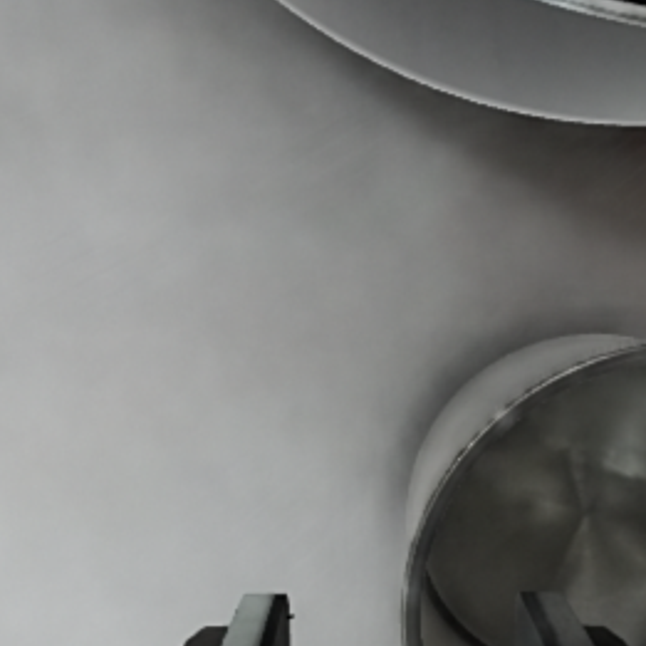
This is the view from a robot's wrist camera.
Checking: how far is the surface at (196, 550) from the surface at (622, 248)? -> As the crow flies, the surface at (196, 550) to the surface at (622, 248) is 12.8 cm.
I'd like the distance from the camera to the surface at (228, 508). -> The surface at (228, 508) lies at roughly 21.6 cm from the camera.
How far is the surface at (454, 288) located from the surface at (360, 602)? -> The segment joining the surface at (454, 288) and the surface at (360, 602) has a length of 8.2 cm.
The surface at (622, 248) is how far from the camera? -> From the lens, the surface at (622, 248) is about 20.6 cm away.
How far is the surface at (360, 602) from me, looking through this camera? -> From where the picture was taken, the surface at (360, 602) is about 21.5 cm away.
depth from camera for the surface at (167, 464) -> From the look of it, the surface at (167, 464) is 21.6 cm from the camera.
Can you measure the surface at (228, 508) to the surface at (23, 147)? -> Straight-line distance, the surface at (228, 508) to the surface at (23, 147): 9.8 cm.
